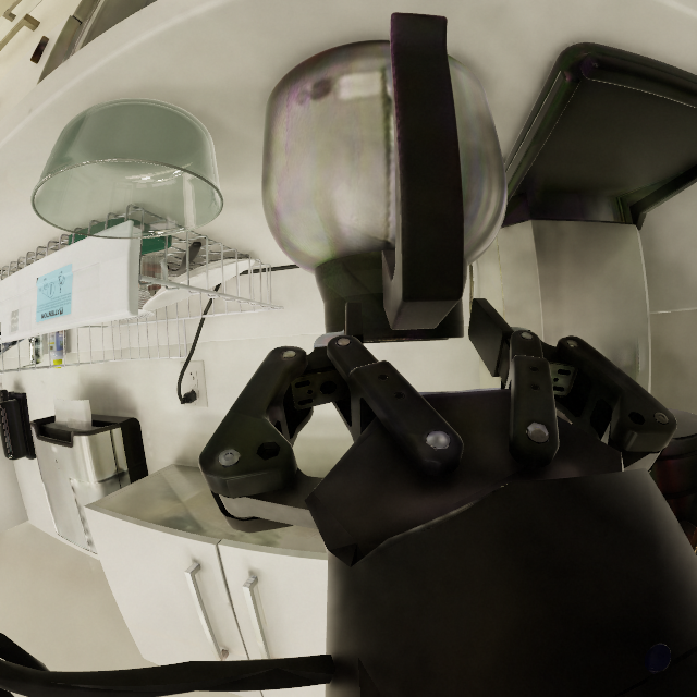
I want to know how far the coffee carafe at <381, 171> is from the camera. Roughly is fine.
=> Its depth is about 15 centimetres.
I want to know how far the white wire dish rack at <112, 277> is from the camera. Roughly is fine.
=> Its depth is about 30 centimetres.
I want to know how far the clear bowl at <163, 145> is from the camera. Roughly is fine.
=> Its depth is about 16 centimetres.
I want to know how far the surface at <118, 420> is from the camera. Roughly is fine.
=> Its depth is about 80 centimetres.
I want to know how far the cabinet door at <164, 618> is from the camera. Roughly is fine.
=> Its depth is about 50 centimetres.
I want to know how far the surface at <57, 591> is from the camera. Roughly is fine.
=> Its depth is about 80 centimetres.
